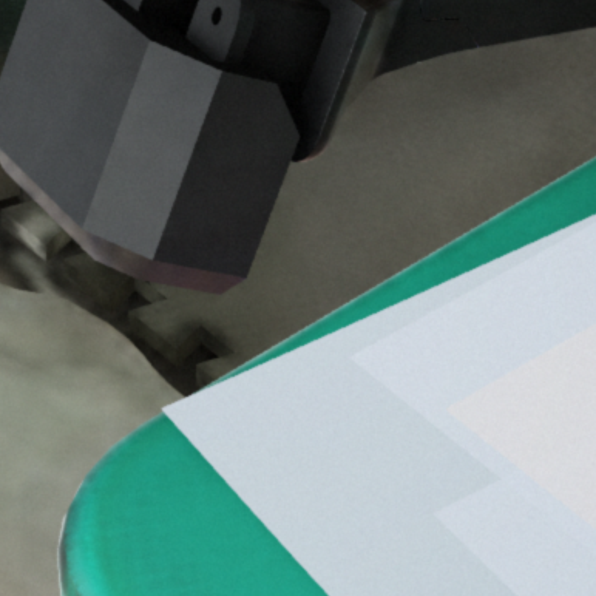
The z-distance from the camera to the point at [14, 317] is 1.63 m.
Going straight from the point at [115, 317] to the point at [531, 13] covers 1.13 m.
Between the point at [192, 132] and the point at [545, 125], the one lying at greater depth is the point at [545, 125].
Seen from the camera, the point at [237, 164] lies at a depth of 0.55 m.
Along the optical axis, the point at [115, 317] is offset behind the point at [531, 13] by 1.12 m.
The depth at the point at [135, 425] is 1.59 m.
